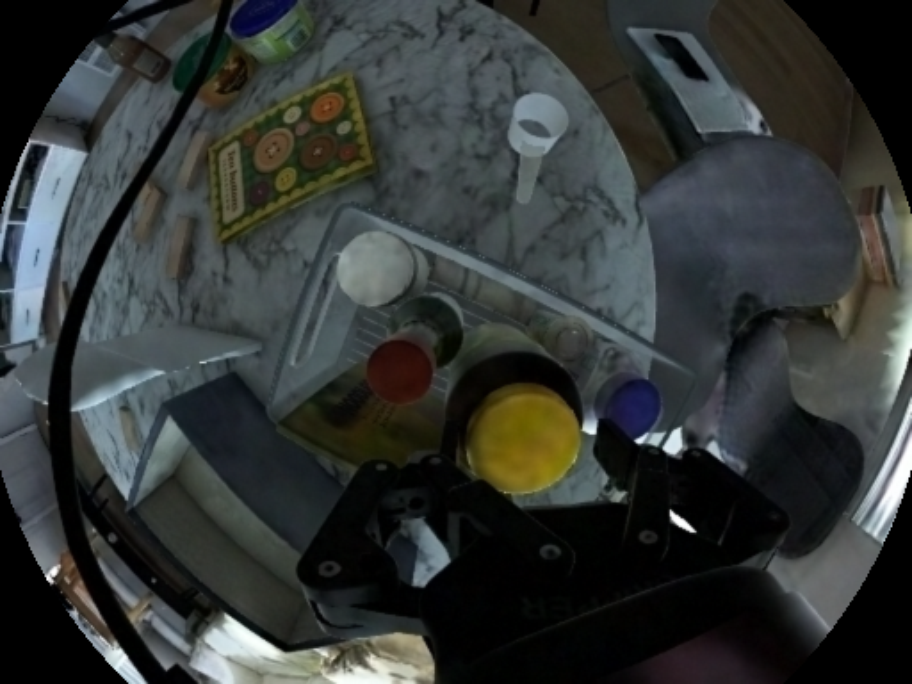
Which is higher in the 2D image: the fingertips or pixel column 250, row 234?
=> pixel column 250, row 234
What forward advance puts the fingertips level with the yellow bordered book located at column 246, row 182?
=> 12.9 cm
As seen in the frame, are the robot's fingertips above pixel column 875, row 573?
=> yes
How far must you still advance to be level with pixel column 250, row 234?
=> 14.2 cm
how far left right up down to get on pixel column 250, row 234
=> 25.9 cm to the left; 13.6 cm up
